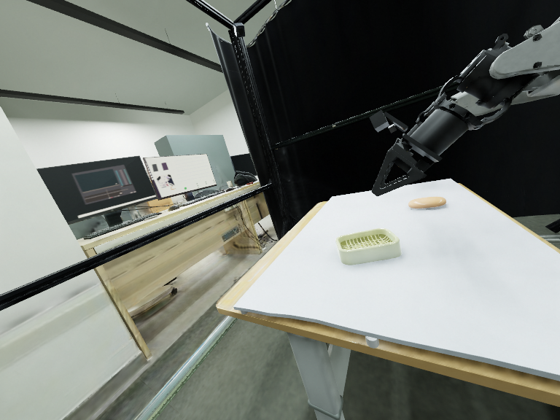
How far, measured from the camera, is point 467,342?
8.09 inches

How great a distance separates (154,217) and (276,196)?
1016 mm

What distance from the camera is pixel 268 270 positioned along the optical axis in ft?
1.521

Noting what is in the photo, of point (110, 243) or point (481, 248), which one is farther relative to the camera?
point (110, 243)

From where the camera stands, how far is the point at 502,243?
1.093ft

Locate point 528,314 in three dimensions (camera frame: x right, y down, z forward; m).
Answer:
(0.288, 0.121, 0.215)

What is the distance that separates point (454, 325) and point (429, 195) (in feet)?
1.857

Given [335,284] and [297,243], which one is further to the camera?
[297,243]

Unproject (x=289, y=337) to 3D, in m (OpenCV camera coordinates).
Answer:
(0.019, 0.246, 0.359)

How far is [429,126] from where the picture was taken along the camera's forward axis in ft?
0.981

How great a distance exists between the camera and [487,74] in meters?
0.252

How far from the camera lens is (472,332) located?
0.698 ft

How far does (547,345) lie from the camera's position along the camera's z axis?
0.184 meters

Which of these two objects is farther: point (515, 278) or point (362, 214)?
point (362, 214)

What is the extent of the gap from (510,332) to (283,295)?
0.965 feet

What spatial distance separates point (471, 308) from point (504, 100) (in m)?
0.288

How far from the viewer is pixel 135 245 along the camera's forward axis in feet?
2.732

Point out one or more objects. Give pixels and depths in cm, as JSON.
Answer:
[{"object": "pale green soap dish", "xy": [381, 247], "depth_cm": 37.4}]
